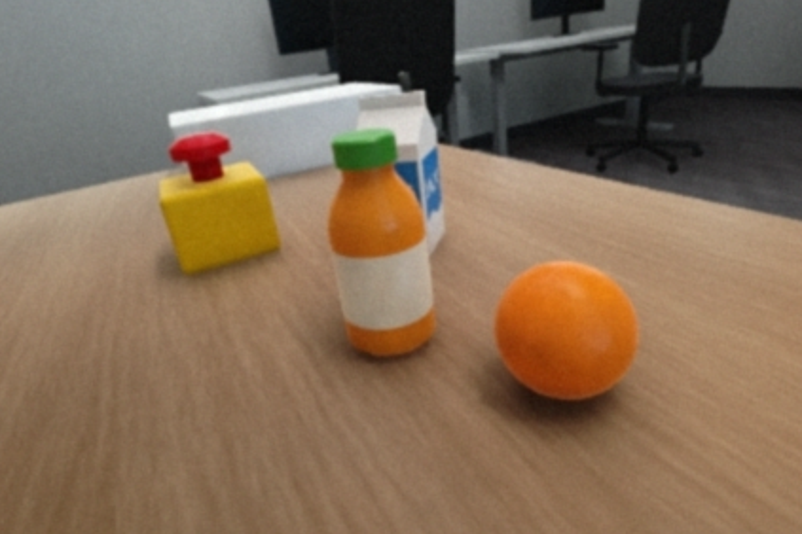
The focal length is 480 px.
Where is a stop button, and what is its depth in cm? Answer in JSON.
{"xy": [234, 218], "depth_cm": 32.2}
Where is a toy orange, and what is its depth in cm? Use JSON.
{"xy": [565, 341], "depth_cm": 15.3}
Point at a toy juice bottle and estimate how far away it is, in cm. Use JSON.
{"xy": [363, 237], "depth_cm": 18.8}
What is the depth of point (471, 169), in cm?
47.9
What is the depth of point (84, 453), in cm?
18.3
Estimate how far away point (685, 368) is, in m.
0.184
